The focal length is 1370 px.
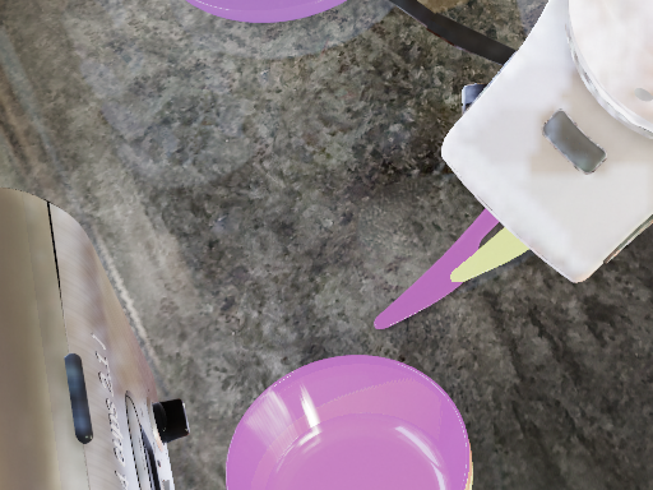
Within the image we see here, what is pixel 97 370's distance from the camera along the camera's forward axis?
1.307 feet

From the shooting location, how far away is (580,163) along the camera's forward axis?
420 mm

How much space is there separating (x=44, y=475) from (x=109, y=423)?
3.7 centimetres

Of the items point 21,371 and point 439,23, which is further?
point 439,23

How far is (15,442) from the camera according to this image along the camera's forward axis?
35.9 centimetres

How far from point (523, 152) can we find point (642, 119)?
0.125 ft

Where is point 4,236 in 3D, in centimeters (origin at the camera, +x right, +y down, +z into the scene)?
(-9.6, -0.2, 40.7)

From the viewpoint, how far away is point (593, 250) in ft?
1.382

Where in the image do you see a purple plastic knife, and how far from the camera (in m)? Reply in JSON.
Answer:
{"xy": [439, 276], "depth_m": 0.793}

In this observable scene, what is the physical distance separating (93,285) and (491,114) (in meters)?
0.136

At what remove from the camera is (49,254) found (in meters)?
0.413

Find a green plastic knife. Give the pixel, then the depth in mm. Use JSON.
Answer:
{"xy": [506, 252], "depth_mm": 794}

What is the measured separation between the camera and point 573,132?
0.420m

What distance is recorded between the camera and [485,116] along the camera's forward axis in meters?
0.429

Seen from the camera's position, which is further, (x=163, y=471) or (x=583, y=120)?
(x=163, y=471)

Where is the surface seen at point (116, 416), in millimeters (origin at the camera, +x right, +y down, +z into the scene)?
(-61, 50, 396)

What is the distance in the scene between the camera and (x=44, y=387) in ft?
1.227

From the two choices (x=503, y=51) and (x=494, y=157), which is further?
(x=503, y=51)
